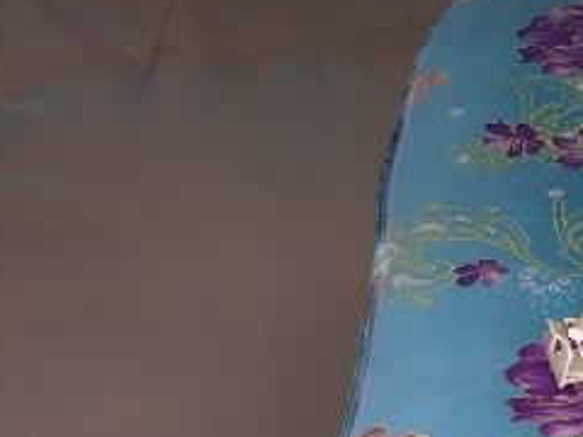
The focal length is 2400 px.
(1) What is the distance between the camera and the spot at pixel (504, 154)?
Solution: 2.26 metres
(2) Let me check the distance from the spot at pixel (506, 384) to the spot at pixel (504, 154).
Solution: 0.39 metres
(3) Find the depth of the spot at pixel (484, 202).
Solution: 2.18 metres
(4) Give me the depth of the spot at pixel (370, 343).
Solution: 1.99 metres
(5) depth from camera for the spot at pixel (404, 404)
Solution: 1.91 metres
